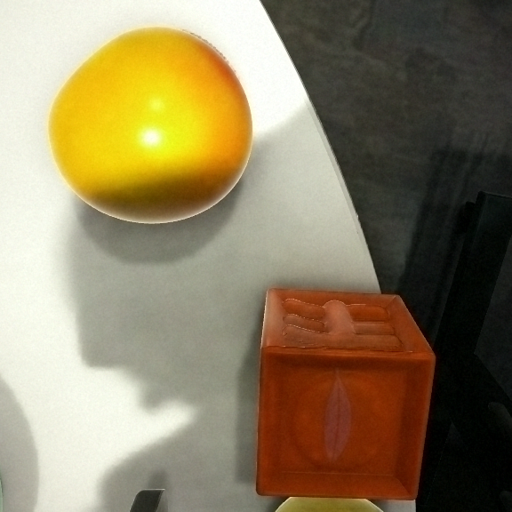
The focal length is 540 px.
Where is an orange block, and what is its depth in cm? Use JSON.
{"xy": [371, 412], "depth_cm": 16.9}
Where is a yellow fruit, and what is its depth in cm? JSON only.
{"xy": [142, 121], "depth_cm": 14.0}
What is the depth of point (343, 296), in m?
0.21
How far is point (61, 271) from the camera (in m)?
0.21
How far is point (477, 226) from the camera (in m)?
0.85
